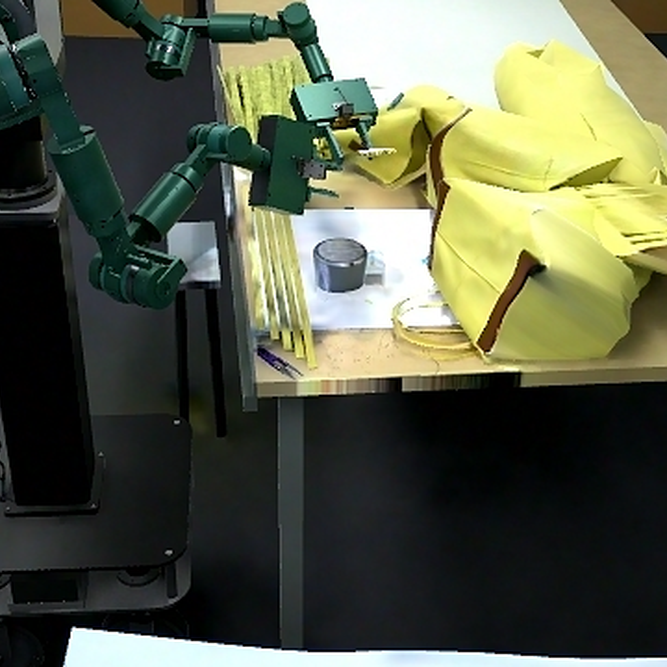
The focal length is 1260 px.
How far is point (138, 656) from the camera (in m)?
1.512
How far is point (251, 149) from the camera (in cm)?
191.1
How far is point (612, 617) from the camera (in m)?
2.689
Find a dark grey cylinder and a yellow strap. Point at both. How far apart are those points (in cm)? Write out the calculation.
Dark grey cylinder: pixel (341, 265), depth ≈ 231.2 cm
Yellow strap: pixel (256, 291), depth ≈ 234.7 cm
Gap across the image ≈ 16.5 cm
Depth gap = 234.7 - 231.2 = 3.5 cm
Distance = √(gap across the image² + depth gap²) = √(16.5² + 3.5²) = 16.9 cm
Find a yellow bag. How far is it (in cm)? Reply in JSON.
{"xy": [553, 286], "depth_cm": 209.1}
